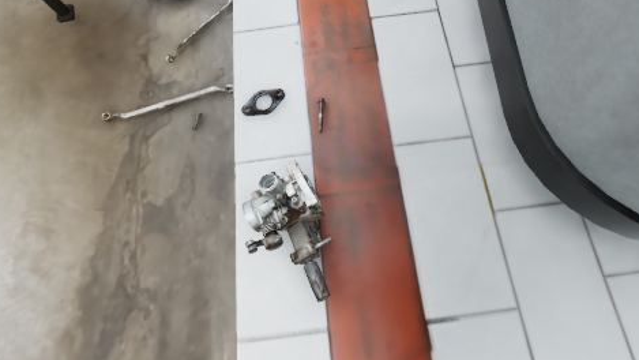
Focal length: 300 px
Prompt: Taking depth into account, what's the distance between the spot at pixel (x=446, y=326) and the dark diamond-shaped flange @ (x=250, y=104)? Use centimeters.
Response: 36.3 cm.

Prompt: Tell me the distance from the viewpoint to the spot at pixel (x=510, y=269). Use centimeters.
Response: 32.5 cm.

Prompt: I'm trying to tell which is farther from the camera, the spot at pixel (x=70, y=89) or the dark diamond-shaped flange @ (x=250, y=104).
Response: The spot at pixel (x=70, y=89).

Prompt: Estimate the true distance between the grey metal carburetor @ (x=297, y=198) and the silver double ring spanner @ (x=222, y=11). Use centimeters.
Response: 38.7 cm.

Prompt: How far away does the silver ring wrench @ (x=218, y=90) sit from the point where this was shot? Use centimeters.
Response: 46.6 cm.

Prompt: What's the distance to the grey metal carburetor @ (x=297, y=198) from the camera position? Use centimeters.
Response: 30.8 cm.

